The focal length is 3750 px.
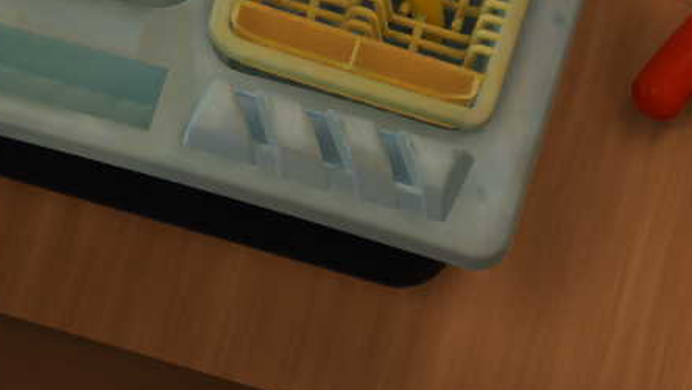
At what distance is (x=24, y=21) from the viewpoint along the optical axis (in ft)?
5.328

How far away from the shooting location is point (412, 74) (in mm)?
1647

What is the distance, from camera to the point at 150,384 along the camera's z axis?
154.5 cm

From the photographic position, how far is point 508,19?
5.374 feet

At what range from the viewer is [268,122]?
1.601 metres

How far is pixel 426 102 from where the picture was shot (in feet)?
5.306

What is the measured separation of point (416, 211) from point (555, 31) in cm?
10.8

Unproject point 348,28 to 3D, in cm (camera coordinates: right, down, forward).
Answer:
(0.1, -7.3, 164.7)

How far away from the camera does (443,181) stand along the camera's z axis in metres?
1.591

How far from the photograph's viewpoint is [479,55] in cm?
169.8

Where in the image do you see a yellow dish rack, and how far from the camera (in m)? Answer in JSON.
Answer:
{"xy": [267, 30], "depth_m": 1.651}

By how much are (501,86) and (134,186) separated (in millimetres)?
165

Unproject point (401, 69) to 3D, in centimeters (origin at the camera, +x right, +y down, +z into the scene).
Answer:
(2.4, -5.5, 164.5)
